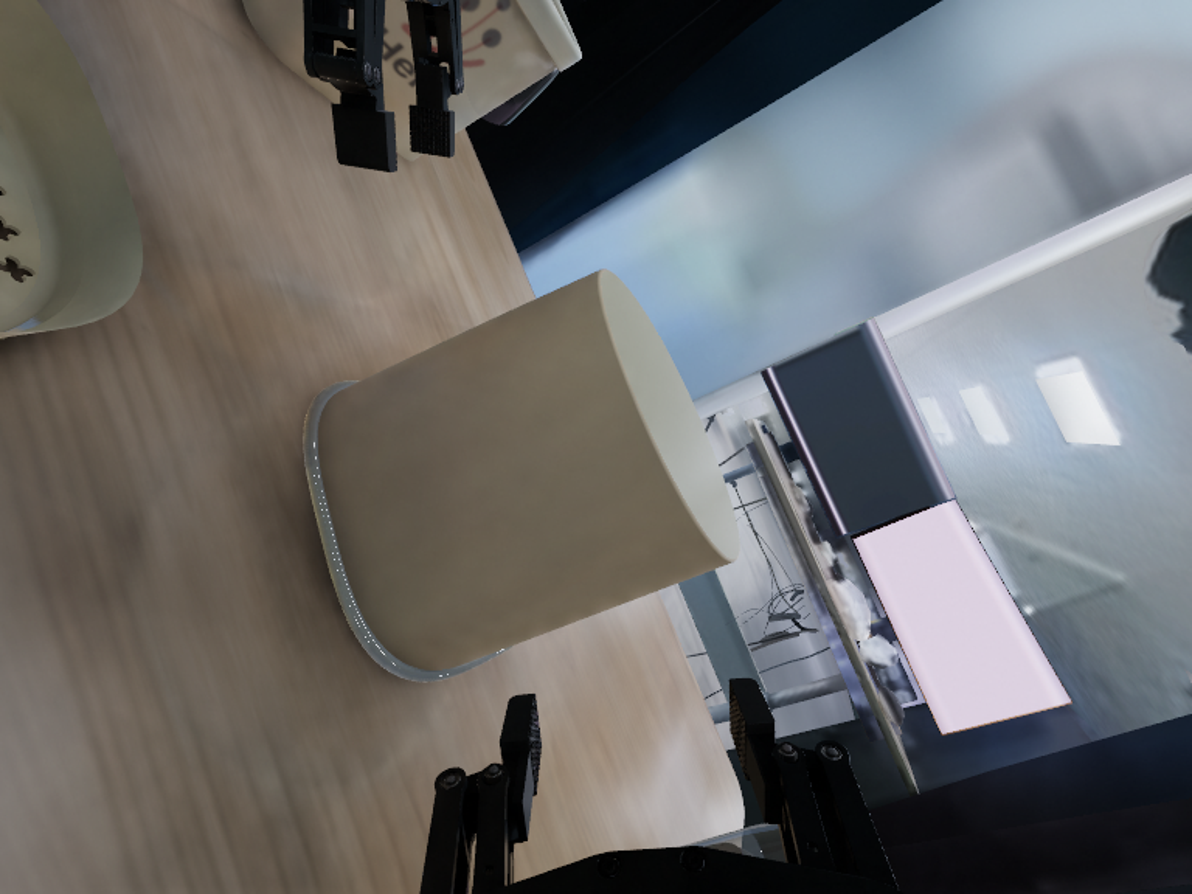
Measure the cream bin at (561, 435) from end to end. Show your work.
Physical size ≈ 16.4 cm
Opposite edges: (326, 556), (693, 404)
Apparent size = √((693 − 326)² + (556 − 404)²) = 397 px
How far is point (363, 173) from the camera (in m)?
0.350
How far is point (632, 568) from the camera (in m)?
0.191
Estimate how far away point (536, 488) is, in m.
0.183
